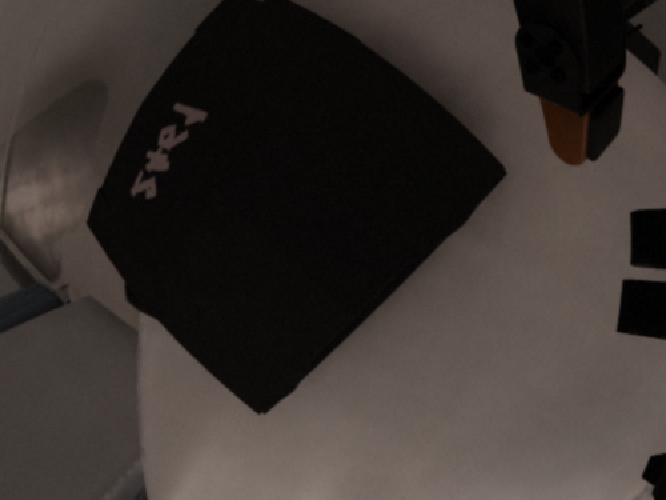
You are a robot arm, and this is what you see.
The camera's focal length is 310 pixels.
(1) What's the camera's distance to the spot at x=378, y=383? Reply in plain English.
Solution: Its depth is about 27.3 cm.
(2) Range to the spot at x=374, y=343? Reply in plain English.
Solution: 26.7 cm from the camera.
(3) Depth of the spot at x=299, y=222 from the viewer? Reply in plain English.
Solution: Close to 20.5 cm.
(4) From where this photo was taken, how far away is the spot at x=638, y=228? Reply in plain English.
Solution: That's 8.4 cm.
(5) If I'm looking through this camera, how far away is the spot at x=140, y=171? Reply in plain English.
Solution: Somewhere near 24.2 cm.
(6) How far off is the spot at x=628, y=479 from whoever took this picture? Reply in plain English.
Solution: Approximately 22.5 cm.
